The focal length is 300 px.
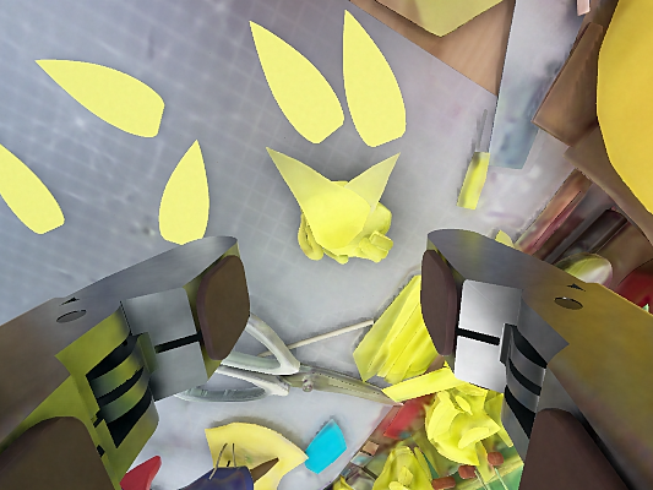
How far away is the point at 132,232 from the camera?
0.597 ft

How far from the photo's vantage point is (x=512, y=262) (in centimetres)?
8.3

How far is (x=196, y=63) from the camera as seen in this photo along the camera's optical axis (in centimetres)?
14.8

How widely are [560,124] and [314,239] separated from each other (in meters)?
0.13

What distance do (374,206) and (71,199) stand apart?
0.549 ft

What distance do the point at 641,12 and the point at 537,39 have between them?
36 millimetres

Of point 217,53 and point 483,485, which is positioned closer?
point 217,53

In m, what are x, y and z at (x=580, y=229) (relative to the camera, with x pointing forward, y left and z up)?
(0.158, -0.146, 0.009)

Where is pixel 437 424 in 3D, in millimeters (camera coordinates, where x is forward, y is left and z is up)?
(179, -70, -111)

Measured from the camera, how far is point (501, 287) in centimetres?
7.1

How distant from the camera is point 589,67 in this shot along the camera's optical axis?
0.12 meters

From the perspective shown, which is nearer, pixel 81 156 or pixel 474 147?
pixel 474 147

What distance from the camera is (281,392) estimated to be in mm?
200

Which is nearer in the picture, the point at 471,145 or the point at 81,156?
the point at 471,145

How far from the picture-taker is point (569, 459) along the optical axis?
0.04 metres

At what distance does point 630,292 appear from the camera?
0.16 metres

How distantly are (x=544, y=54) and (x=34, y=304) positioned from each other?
1.041 feet

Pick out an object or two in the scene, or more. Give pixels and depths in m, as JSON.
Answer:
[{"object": "yellow foam petal", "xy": [132, 105], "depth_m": 0.156}, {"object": "small yellow foam flower", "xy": [327, 206], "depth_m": 0.135}, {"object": "grey-blue flat strip", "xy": [538, 44], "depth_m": 0.127}, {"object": "brown red scrap", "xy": [549, 214], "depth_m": 0.153}]
